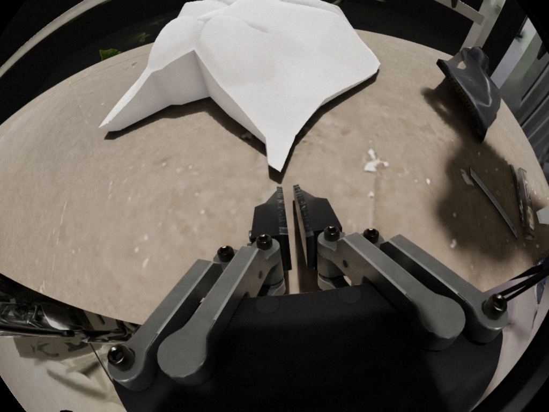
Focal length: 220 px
Query: Could you tell me how far apart the narrow rectangular blade case @ (x=523, y=173) and the grey metal knife blade @ (x=482, y=187) really are?
[A] 11 cm [B] 18 cm
Result: A
Query: which is nearer, the glossy black sculpted panel @ (x=462, y=78) or the narrow rectangular blade case @ (x=523, y=173)
[A] the glossy black sculpted panel [B] the narrow rectangular blade case
Result: B
Query: Range to the grey metal knife blade @ (x=482, y=187)?
[A] 26 cm [B] 14 cm
Result: B
Query: What is the distance between the camera and the white animal mask @ (x=262, y=92)?
[A] 25 cm [B] 4 cm [C] 8 cm [D] 14 cm
Result: D
Query: What's the distance from my viewpoint to the surface at (x=67, y=136)?
[A] 8 cm [B] 18 cm [C] 12 cm
Result: B
